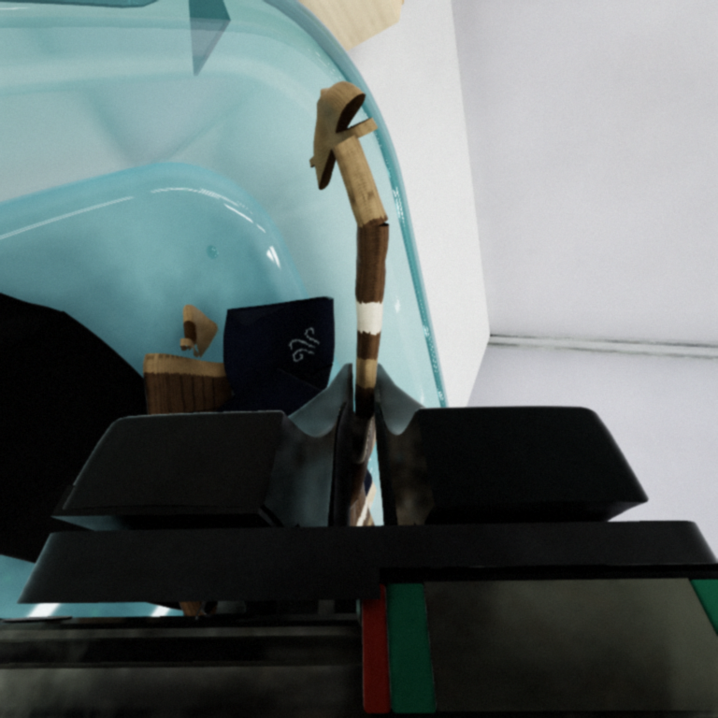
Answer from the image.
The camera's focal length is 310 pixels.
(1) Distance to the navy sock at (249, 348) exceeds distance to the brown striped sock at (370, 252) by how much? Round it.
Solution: roughly 7 centimetres
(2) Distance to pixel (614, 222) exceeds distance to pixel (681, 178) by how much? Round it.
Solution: roughly 7 centimetres
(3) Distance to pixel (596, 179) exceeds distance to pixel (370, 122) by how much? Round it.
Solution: roughly 39 centimetres
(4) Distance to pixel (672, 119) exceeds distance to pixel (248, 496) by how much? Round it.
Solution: roughly 37 centimetres
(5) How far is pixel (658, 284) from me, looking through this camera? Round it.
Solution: roughly 54 centimetres
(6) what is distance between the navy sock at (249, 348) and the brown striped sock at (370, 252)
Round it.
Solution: roughly 10 centimetres
